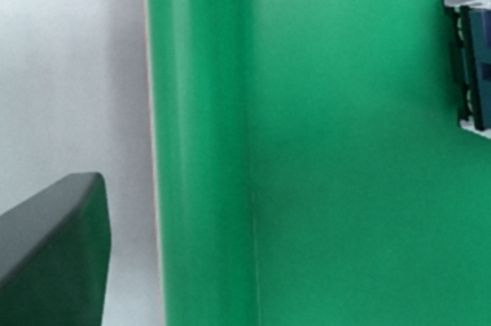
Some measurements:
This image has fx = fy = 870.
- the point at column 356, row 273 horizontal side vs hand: right
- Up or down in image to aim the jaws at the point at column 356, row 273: down
